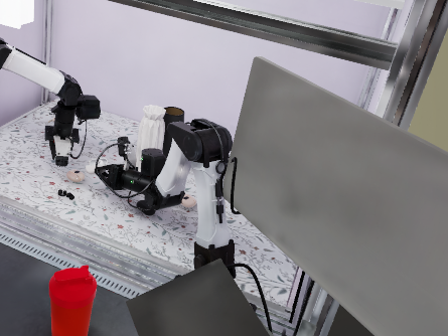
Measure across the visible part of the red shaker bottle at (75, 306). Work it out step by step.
True size ≈ 8.2 cm
Endpoints: (50, 306), (92, 306)
Apparent size = 92 - 50 = 42 px
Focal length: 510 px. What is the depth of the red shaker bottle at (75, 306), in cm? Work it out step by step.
Depth = focal length * true size / apparent size = 510 * 8.2 / 42 = 99.6 cm
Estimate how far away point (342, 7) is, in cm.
156.5
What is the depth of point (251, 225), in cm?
148.7
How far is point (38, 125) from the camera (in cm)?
189.5
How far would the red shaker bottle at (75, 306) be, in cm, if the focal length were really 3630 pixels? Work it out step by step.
Depth = focal length * true size / apparent size = 3630 * 8.2 / 42 = 708.7 cm
